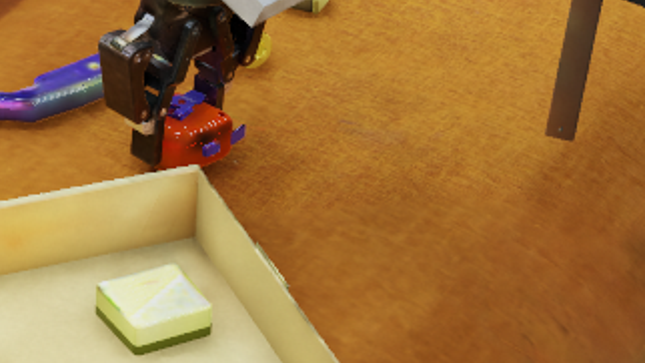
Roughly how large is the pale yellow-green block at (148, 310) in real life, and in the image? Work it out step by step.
Real size ~ 6.1 cm
Endpoints: (104, 323), (204, 296)
Size in pixels = sqrt((204 - 104)**2 + (323 - 296)**2) = 104 px
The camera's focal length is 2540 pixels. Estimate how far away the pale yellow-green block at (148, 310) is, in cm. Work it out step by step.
Depth = focal length * real size / size in pixels = 2540 * 6.1 / 104 = 149.0 cm
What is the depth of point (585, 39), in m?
1.507
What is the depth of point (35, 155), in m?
1.673
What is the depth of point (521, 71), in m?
1.776
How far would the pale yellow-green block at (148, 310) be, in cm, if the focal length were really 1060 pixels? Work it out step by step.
Depth = focal length * real size / size in pixels = 1060 * 6.1 / 104 = 62.2 cm
